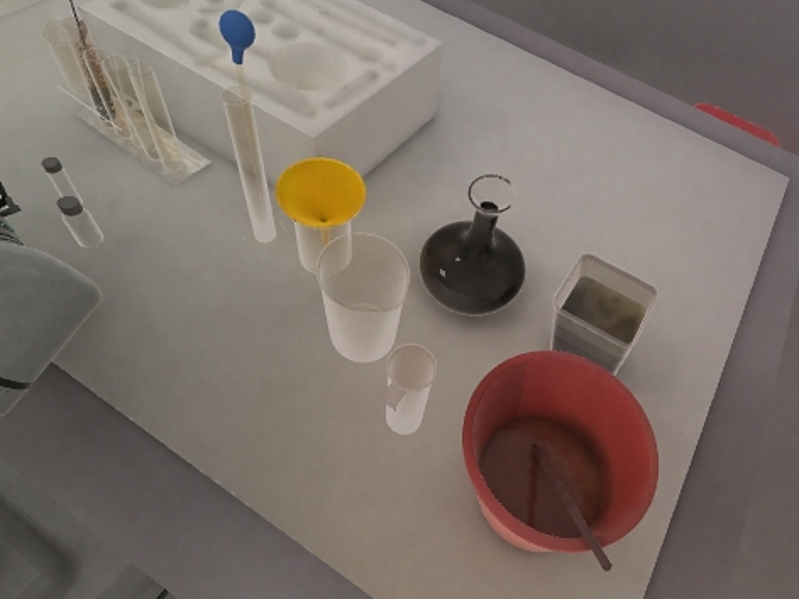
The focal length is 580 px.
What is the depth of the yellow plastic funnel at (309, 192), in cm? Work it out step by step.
Actual size: about 11.3 cm
Edges: (276, 192), (365, 192)
Size in the image = 365 - 276 = 89 px
Depth = focal length * actual size / size in the image = 580 * 11.3 / 89 = 73.6 cm
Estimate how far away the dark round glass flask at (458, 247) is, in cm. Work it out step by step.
Actual size: about 13.7 cm
Edges: (419, 253), (514, 240)
Size in the image = sqrt((514 - 419)^2 + (253 - 240)^2) = 96 px
Depth = focal length * actual size / size in the image = 580 * 13.7 / 96 = 82.8 cm
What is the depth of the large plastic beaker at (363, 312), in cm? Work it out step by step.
Actual size: about 16.7 cm
Edges: (363, 233), (363, 362)
Size in the image = 362 - 233 = 129 px
Depth = focal length * actual size / size in the image = 580 * 16.7 / 129 = 75.1 cm
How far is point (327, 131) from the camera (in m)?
0.798
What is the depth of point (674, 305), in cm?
90.1
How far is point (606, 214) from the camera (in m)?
0.998
